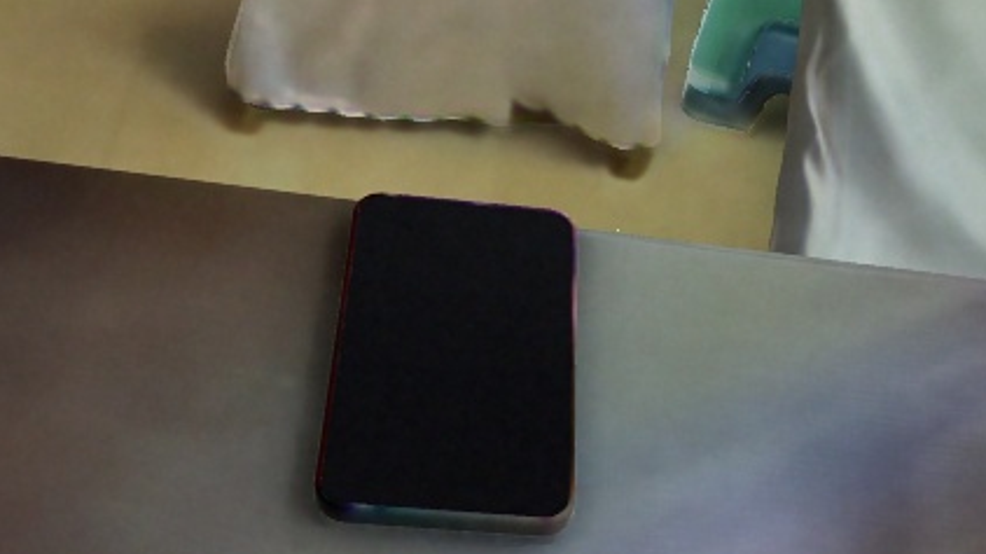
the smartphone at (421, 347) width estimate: 9 cm
